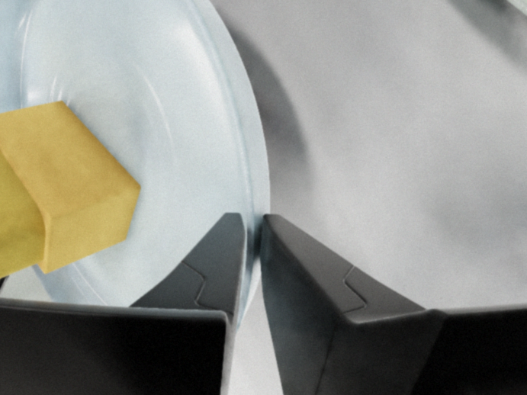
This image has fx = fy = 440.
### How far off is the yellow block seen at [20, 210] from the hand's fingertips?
7.4 centimetres

